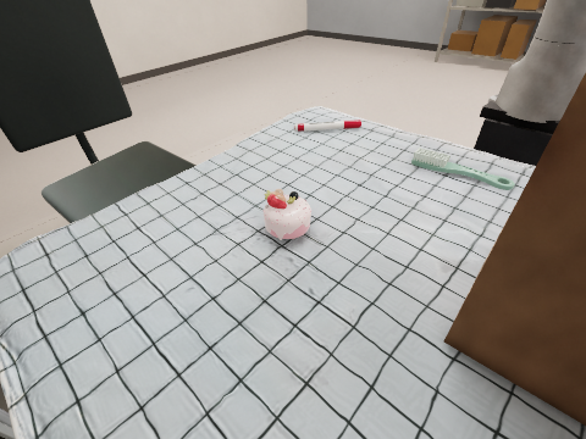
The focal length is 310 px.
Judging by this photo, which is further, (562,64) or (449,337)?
(562,64)

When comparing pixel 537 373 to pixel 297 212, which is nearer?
pixel 537 373

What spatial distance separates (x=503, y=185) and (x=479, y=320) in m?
0.309

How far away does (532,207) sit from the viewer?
215mm

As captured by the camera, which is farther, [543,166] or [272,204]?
[272,204]

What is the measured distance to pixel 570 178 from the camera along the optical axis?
19.5 centimetres

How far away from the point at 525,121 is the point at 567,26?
0.171 m

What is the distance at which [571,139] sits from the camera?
18.8cm

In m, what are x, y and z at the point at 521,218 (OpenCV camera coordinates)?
(0.161, 0.000, 0.222)

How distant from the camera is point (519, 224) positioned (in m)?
0.225

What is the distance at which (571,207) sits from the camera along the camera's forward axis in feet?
0.659

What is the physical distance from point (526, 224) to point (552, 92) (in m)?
0.578

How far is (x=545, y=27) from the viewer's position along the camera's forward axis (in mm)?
590

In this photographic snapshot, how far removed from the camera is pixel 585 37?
55.7cm

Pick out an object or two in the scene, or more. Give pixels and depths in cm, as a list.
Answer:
- pink cake toy [293,211]: 41.8 cm
- green brush [425,160]: 55.1 cm

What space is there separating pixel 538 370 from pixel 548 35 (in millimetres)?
627

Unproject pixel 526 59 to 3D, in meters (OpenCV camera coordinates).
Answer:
(0.470, -0.323, 0.637)

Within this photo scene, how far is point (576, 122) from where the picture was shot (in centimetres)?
18.3
